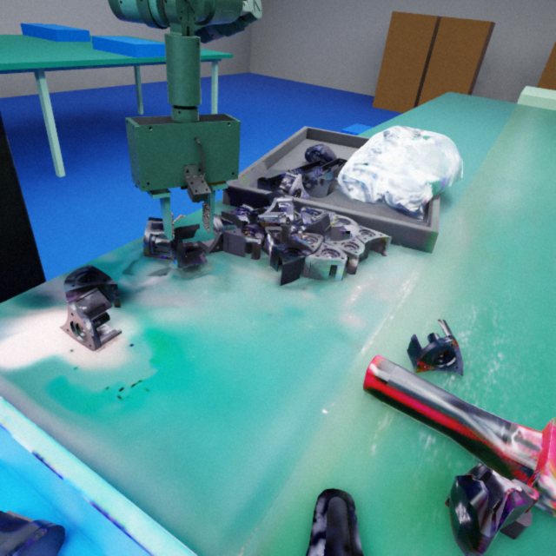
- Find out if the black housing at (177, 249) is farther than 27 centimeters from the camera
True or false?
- True
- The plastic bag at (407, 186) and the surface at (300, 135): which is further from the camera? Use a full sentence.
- In terms of distance to the camera, between the plastic bag at (407, 186) and the surface at (300, 135) the larger belongs to the surface at (300, 135).
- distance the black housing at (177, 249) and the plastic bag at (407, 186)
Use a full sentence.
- Going straight from the black housing at (177, 249) to the plastic bag at (407, 186) covers 54.7 centimeters.
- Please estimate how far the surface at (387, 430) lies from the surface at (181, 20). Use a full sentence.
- The estimated distance from the surface at (181, 20) to the surface at (387, 430) is 52.6 centimeters.
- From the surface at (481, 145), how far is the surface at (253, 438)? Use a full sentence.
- The distance from the surface at (481, 145) to the surface at (253, 438) is 159.0 centimeters.
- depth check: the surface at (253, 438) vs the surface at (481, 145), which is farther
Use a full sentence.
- Of the two, the surface at (253, 438) and the surface at (481, 145), the farther is the surface at (481, 145).
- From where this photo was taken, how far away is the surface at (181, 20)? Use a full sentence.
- The range from the camera to the surface at (181, 20) is 47.5 centimeters.
